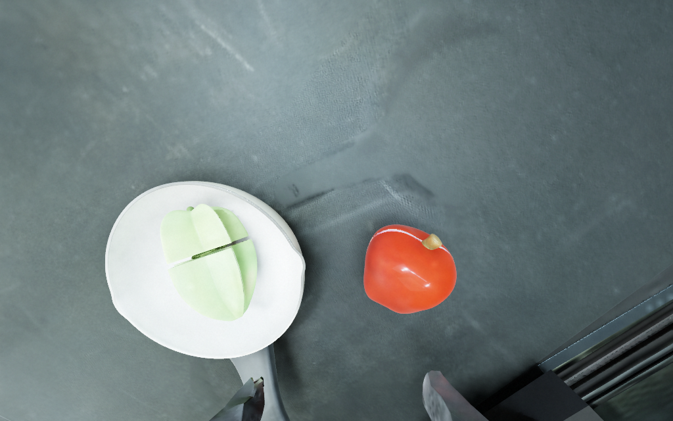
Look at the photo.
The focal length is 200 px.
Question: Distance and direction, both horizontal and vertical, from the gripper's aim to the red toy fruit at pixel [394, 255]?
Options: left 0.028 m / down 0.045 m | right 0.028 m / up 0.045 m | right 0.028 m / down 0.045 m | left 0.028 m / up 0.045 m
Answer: right 0.028 m / up 0.045 m

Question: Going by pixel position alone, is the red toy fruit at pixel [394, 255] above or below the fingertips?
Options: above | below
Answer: above

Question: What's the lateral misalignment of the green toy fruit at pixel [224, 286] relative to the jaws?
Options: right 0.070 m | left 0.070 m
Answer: left 0.070 m

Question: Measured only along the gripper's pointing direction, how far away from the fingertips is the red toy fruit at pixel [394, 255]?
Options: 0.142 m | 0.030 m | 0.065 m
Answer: 0.030 m

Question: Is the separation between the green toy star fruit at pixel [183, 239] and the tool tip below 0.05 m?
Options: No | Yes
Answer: No

